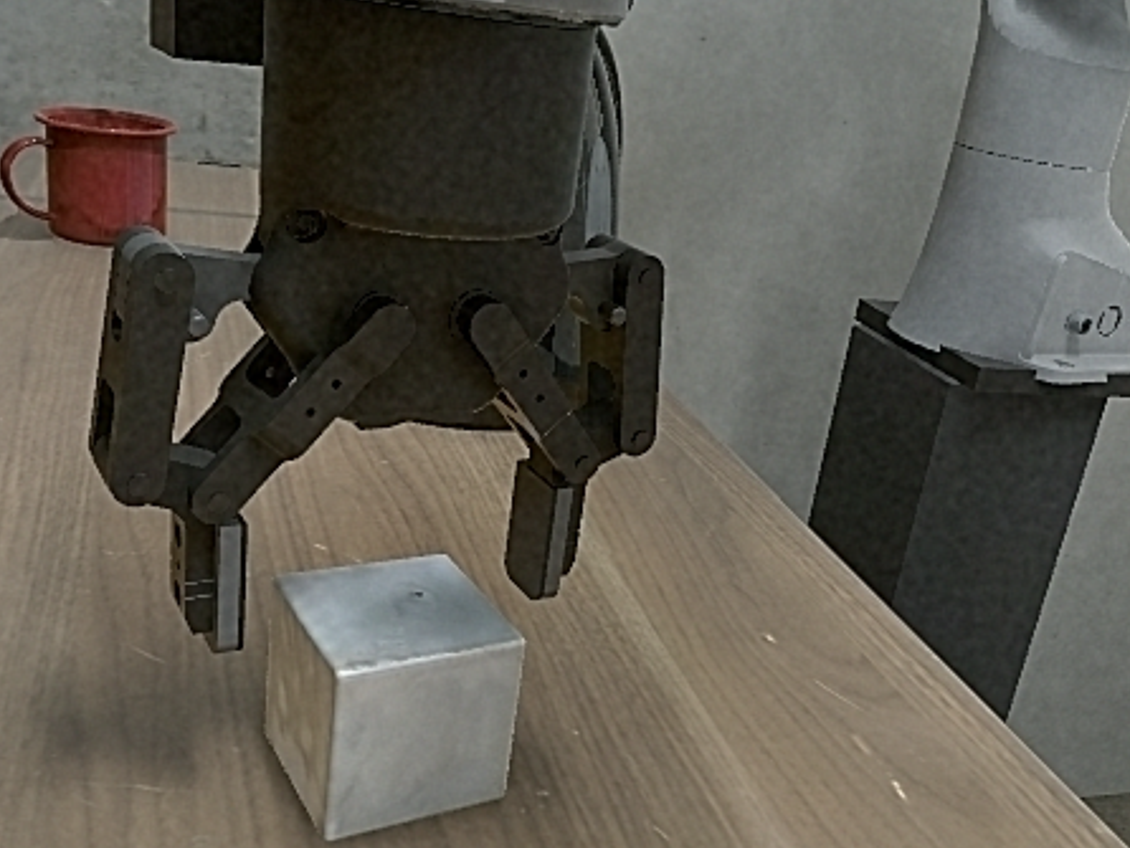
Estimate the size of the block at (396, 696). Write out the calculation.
Actual span ≈ 7.3 cm
Edges: (379, 562), (412, 819)
Span in the image = √((412 - 379)² + (819 - 562)²) = 259 px
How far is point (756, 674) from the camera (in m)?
0.436
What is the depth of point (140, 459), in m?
0.272
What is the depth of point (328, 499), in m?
0.518
